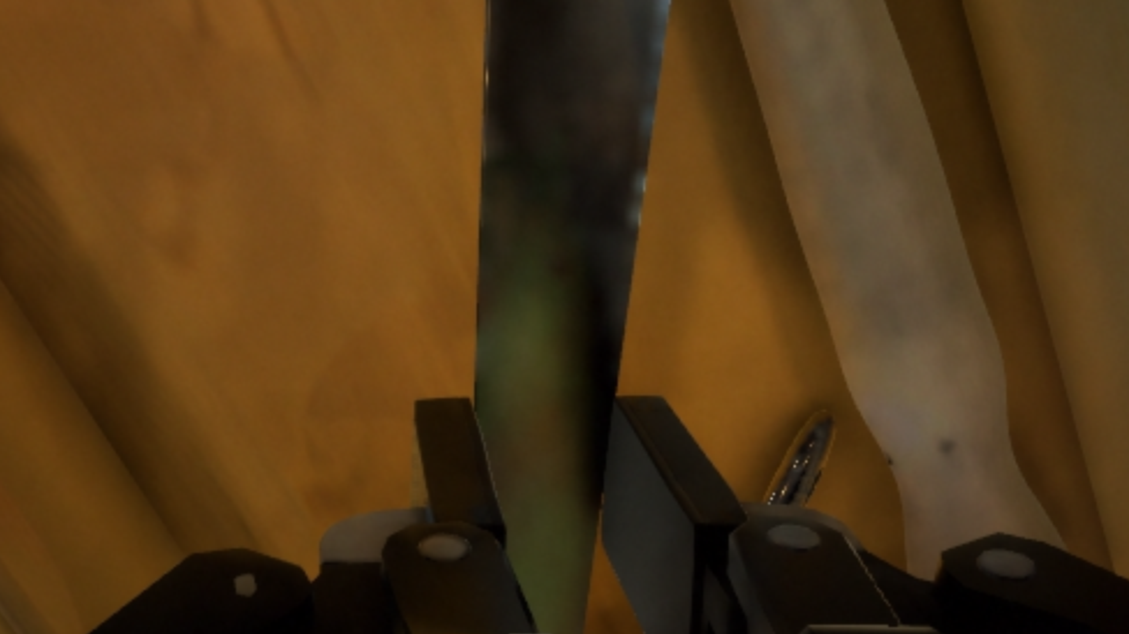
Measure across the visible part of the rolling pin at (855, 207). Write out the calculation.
Real size ≈ 3.5 cm
Edge pixels: (796, 227), (945, 178)
Size in the image = √((945 - 796)² + (227 - 178)²) = 157 px
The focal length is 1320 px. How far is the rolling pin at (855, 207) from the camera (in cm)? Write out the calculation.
Distance from the camera = focal length × real size / size in the image = 1320 × 3.5 / 157 = 29.4 cm
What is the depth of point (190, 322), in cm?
34.1
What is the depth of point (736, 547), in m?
0.128
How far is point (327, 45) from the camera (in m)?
0.312
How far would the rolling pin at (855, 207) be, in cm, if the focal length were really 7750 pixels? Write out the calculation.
Distance from the camera = focal length × real size / size in the image = 7750 × 3.5 / 157 = 172.8 cm
